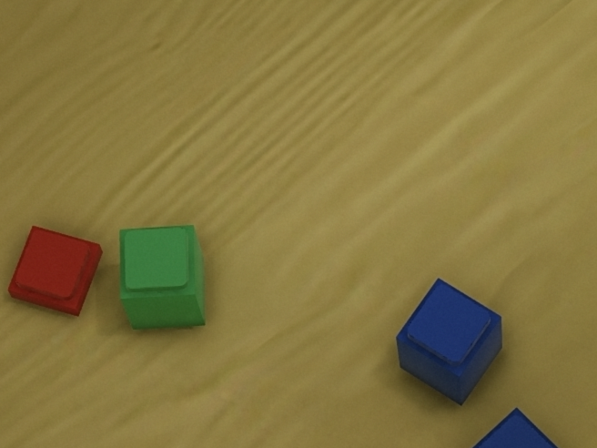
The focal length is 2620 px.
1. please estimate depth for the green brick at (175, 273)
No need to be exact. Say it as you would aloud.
Forty-four inches
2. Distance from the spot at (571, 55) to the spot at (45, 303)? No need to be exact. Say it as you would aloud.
Ten inches
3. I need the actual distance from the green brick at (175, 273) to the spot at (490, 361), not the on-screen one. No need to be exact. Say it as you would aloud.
Six inches
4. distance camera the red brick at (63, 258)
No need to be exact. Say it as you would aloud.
Forty-five inches
